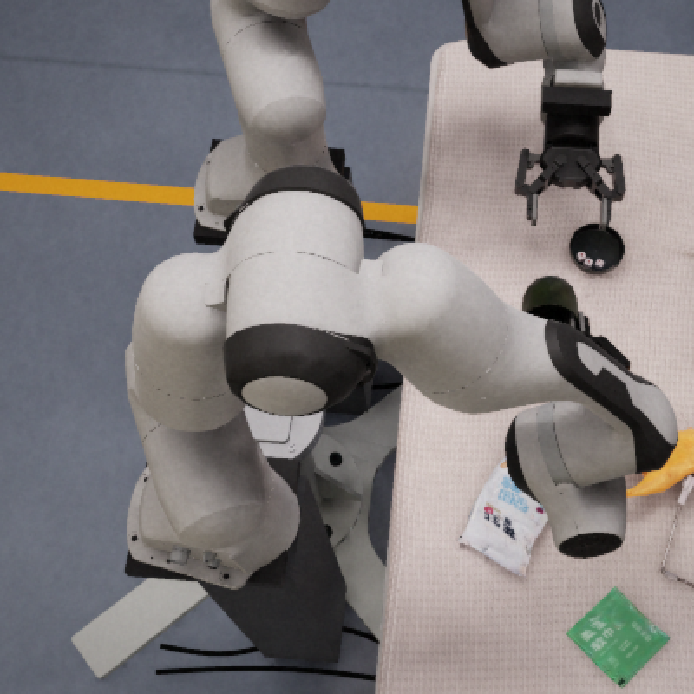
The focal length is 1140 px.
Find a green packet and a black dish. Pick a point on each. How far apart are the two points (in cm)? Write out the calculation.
Green packet: at (613, 649), depth ~ 145.9 cm
Black dish: at (594, 236), depth ~ 170.7 cm
Offset across the image ~ 55.4 cm
Depth offset = 170.7 - 145.9 = 24.8 cm
Total distance = sqrt(offset across the image**2 + depth offset**2) = sqrt(55.4**2 + 24.8**2) = 60.7 cm
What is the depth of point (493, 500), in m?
1.509
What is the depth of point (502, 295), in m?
1.671
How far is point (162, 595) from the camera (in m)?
2.169
